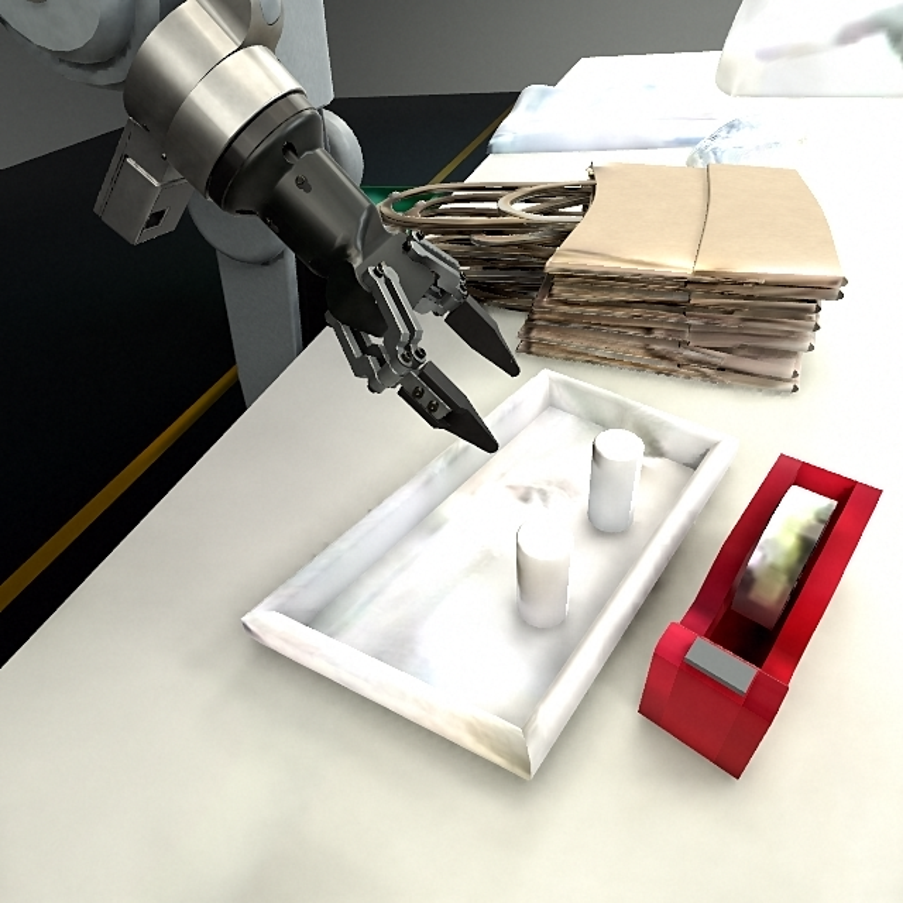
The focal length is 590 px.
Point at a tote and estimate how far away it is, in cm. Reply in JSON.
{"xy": [649, 199], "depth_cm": 72.3}
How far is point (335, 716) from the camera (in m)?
0.370
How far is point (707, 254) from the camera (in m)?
0.582
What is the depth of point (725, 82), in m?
1.621
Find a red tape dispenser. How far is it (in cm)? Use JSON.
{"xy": [711, 676], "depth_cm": 29.2}
